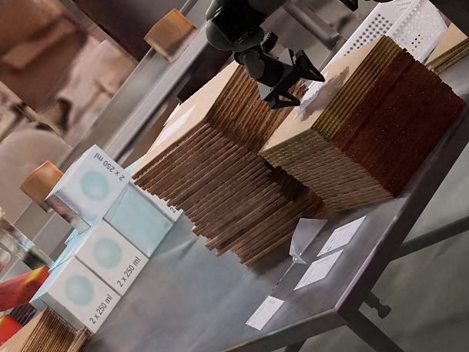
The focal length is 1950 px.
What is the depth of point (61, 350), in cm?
510.1
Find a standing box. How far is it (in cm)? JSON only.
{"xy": [111, 249], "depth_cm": 526.7}
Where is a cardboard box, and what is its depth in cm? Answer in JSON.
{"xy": [214, 120], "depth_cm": 410.3}
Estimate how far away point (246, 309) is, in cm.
413.3
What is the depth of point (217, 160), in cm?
414.3
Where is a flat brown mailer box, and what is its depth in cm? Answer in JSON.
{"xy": [382, 70], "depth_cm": 387.5}
